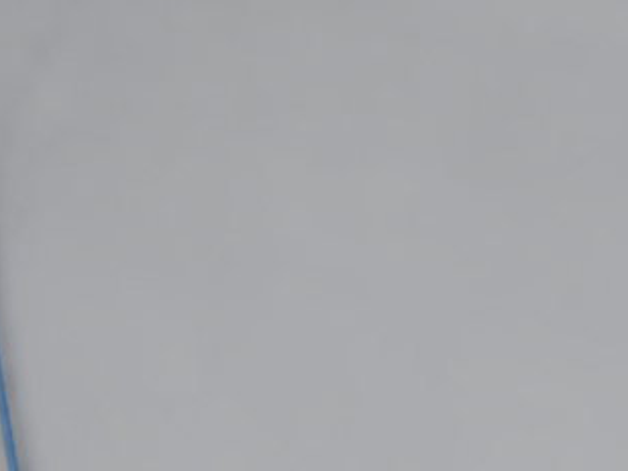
Q1. From where this photo was taken, how far away is the surface at (227, 353)? A rough figure will do.
A1. 60 centimeters

Q2. depth from camera for the surface at (565, 278)
A rough figure will do.
A2. 58 centimeters

Q3. What's the depth of the surface at (84, 219) in this frame? A rough figure will do.
A3. 60 centimeters

Q4. Does the gap between the lens and the surface at (419, 274) exceed 100 centimeters?
A4. no

Q5. At what distance from the camera does the surface at (335, 257) appear? A rough figure will do.
A5. 59 centimeters

Q6. distance from camera to the surface at (370, 98)? A rough figure will do.
A6. 58 centimeters

Q7. Report the depth value at the surface at (580, 182). A rough figure will do.
A7. 57 centimeters

Q8. Please determine how far apart the surface at (565, 278) and the surface at (227, 353) are. A rough figure will do.
A8. 11 centimeters

